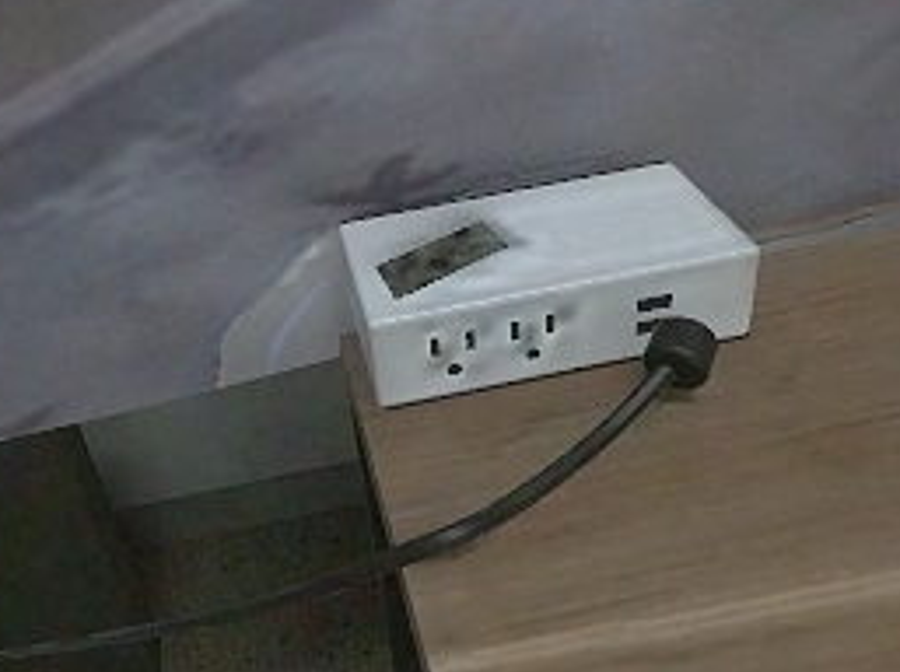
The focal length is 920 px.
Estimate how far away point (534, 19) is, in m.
0.343
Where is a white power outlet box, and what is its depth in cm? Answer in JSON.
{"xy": [562, 295], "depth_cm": 32.1}
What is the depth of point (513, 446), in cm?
31.4
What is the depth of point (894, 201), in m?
0.431
